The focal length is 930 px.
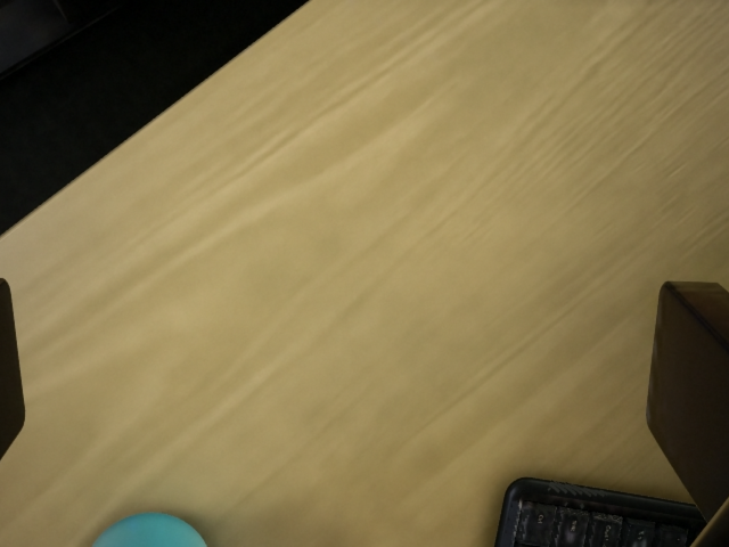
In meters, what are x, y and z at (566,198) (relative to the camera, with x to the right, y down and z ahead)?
(0.111, -0.041, 0.509)

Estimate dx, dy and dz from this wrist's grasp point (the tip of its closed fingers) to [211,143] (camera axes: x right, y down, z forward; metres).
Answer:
(-0.073, -0.072, 0.329)

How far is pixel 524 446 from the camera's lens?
513 millimetres

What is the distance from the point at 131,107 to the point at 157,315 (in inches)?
31.03

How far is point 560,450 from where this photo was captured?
1.700ft

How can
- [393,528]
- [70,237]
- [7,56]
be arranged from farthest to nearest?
[7,56] → [393,528] → [70,237]

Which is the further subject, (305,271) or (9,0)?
(9,0)

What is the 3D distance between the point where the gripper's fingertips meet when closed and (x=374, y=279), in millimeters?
352

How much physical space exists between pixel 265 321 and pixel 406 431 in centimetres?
9.7

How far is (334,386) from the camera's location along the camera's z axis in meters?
0.488

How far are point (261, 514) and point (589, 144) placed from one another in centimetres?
26.6

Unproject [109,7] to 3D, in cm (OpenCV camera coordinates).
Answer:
(-31.3, -32.7, 113.5)

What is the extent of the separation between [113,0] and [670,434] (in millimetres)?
1133

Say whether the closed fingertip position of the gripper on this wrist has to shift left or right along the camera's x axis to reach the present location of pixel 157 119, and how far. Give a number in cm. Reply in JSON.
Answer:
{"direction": "left", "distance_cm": 9.9}

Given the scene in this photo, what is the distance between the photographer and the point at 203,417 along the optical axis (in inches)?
18.68

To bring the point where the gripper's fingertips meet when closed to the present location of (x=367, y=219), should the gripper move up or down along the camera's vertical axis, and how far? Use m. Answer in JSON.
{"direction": "up", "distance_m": 0.034}

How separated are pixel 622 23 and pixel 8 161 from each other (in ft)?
2.895

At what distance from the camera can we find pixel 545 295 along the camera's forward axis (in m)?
0.510

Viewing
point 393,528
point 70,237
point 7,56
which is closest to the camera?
point 70,237

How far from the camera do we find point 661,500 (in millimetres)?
510

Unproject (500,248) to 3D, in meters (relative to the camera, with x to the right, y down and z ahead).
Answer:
(0.074, -0.013, 0.503)

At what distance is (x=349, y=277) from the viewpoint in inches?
19.13

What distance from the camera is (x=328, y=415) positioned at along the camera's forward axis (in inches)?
19.23

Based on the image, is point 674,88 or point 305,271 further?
point 674,88

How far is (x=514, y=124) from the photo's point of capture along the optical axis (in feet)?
1.641

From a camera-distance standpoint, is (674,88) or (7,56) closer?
(674,88)

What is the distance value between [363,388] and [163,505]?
4.70 inches
